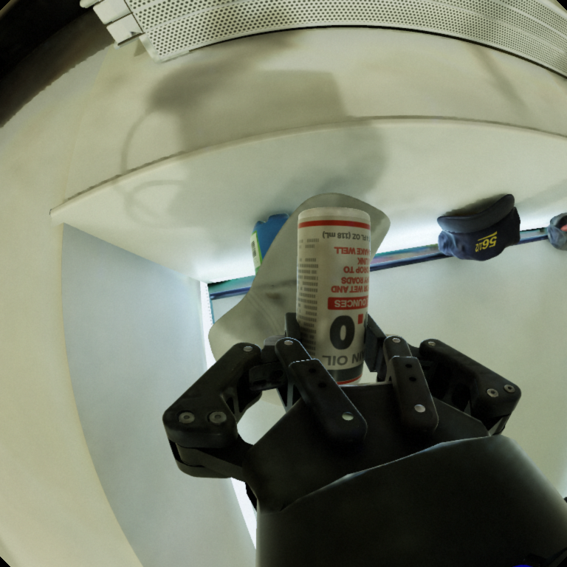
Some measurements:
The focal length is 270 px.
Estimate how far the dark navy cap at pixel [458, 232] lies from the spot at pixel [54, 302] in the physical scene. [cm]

60 cm

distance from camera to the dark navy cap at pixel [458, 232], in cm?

43 cm

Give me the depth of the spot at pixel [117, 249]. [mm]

300 mm

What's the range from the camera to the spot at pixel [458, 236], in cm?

44 cm

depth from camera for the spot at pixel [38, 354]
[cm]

19 cm

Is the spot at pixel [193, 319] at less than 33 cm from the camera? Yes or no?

no

